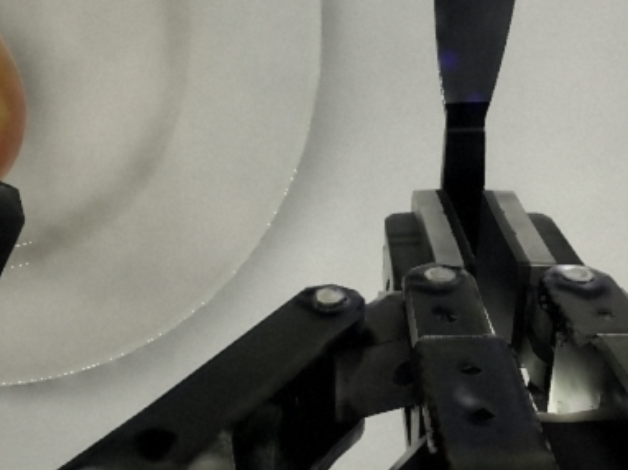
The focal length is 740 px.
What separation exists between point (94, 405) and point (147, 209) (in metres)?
0.107

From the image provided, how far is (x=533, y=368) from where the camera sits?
0.128m

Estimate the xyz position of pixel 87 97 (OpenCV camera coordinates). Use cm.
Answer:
(-7.2, -4.4, 23.6)

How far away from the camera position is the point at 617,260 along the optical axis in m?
0.272

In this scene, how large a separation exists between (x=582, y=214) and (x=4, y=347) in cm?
21.0

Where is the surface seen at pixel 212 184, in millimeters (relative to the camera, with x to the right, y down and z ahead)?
(-32, -16, 234)

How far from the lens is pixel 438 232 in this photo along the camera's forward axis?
0.141 m

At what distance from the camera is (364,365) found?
0.116m

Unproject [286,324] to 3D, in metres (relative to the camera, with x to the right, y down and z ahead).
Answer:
(-0.004, 0.013, 0.111)

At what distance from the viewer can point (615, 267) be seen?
273 mm

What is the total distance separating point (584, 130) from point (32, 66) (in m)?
0.181

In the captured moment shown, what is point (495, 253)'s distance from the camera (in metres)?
0.146

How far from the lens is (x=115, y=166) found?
246 millimetres

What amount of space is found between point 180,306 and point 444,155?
124 mm

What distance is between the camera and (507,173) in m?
0.257

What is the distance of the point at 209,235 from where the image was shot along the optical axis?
23.9 centimetres

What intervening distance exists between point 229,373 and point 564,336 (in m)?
0.050
